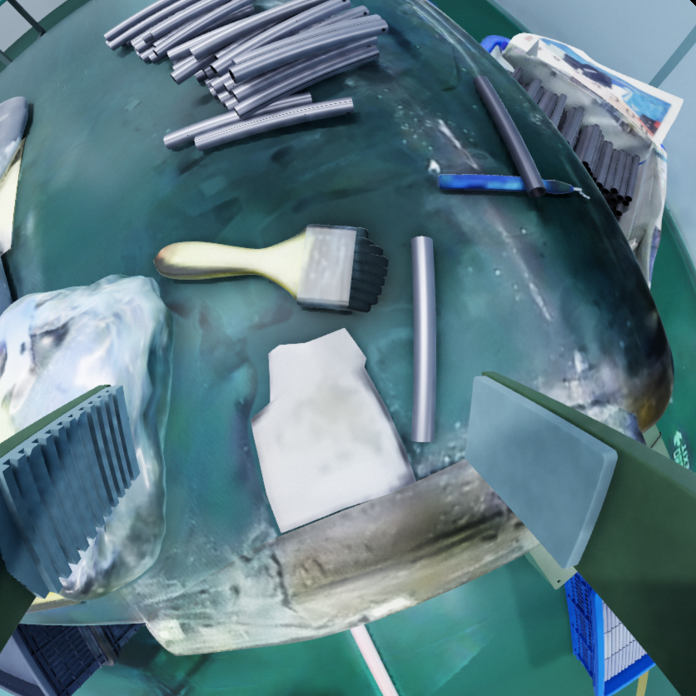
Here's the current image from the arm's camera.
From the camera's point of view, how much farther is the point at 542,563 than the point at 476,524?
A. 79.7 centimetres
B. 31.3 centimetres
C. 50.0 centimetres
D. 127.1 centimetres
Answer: C
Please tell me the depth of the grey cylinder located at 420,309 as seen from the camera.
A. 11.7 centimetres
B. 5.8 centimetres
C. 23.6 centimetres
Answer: C
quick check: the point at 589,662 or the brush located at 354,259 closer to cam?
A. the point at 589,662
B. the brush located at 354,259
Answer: B
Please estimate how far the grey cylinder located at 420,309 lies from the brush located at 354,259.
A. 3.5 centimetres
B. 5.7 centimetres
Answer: B
